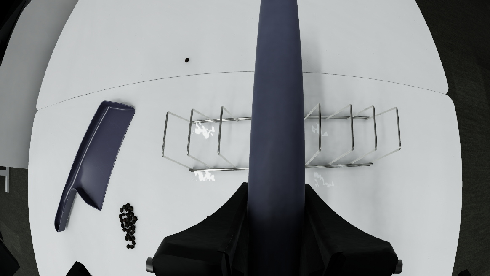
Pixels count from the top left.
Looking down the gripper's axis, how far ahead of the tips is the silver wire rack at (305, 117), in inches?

8.5 inches.

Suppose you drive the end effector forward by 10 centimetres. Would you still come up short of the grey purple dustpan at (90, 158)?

Yes.

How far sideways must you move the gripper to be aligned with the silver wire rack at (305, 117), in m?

0.049 metres right.

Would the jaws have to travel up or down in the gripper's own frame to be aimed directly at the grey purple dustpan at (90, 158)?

Down.

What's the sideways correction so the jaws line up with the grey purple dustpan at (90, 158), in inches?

15.3 inches left.

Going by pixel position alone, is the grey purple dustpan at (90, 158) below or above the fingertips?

Above.

